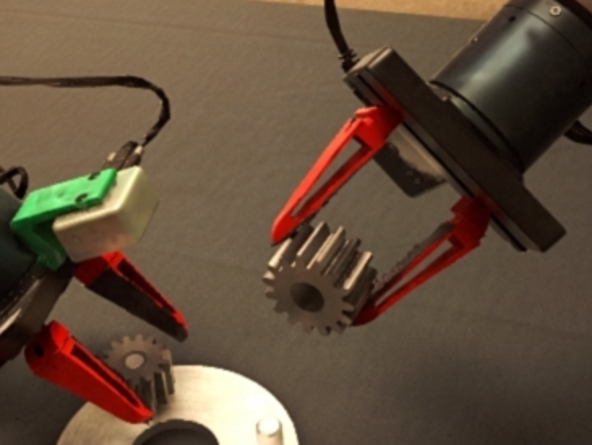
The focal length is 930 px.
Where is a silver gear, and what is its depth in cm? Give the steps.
Location: (320, 283)
Edge pixels: (289, 324), (345, 240)
Span in pixels = √((345 - 289)² + (324 - 240)²) = 101 px
Physical span ≈ 4.4 cm
Distance = focal length · physical span / span in pixels = 930 · 4.4 / 101 = 40.5 cm
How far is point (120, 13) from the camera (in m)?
1.035
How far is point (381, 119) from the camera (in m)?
0.388
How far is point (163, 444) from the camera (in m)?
0.532
